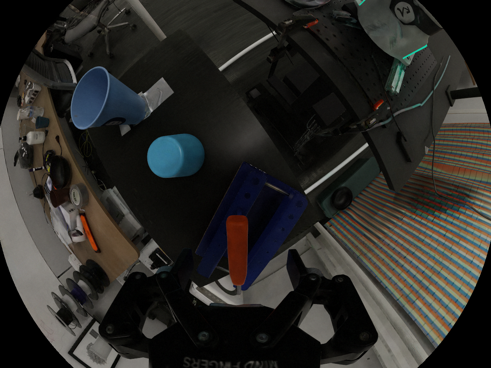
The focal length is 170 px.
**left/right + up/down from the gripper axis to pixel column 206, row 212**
Left 0.067 metres, then down 0.022 metres

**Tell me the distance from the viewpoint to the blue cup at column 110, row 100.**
About 0.158 metres

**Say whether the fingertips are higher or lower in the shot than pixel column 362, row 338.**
Higher

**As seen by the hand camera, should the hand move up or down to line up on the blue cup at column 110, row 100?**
Up

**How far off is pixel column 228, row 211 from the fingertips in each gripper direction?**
Left 0.017 metres, then up 0.011 metres, then forward 0.078 metres

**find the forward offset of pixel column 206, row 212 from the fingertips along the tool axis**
About 0.160 metres

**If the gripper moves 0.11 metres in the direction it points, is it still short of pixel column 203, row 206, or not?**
Yes

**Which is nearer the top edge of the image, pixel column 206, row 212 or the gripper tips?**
Pixel column 206, row 212

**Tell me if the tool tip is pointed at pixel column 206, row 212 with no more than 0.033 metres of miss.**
No

